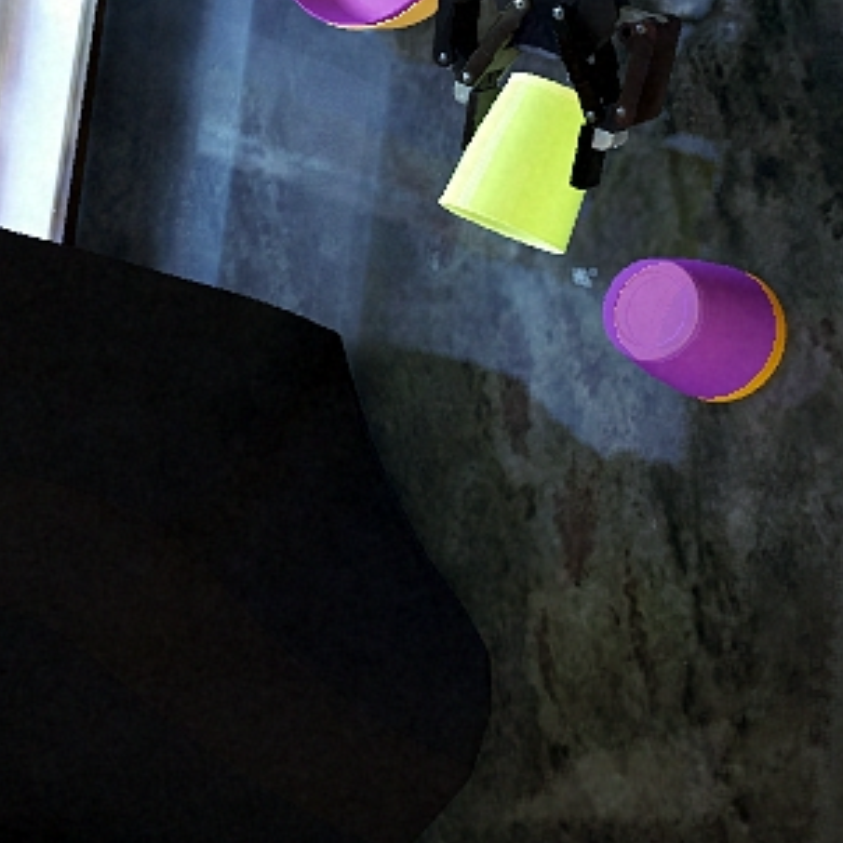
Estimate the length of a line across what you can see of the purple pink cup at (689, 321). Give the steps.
Physical span: about 6.9 cm
Edge pixels: (661, 379), (717, 265)
Span in pixels = sqrt((717 - 661)^2 + (379 - 265)^2) = 127 px
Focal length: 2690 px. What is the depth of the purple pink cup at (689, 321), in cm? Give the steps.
Distance from the camera = focal length * physical span / span in pixels = 2690 * 6.9 / 127 = 146.1 cm
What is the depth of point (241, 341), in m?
1.560
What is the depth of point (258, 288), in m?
1.700
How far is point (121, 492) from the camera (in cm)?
154.6
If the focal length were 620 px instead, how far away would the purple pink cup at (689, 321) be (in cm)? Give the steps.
Distance from the camera = focal length * physical span / span in pixels = 620 * 6.9 / 127 = 33.7 cm
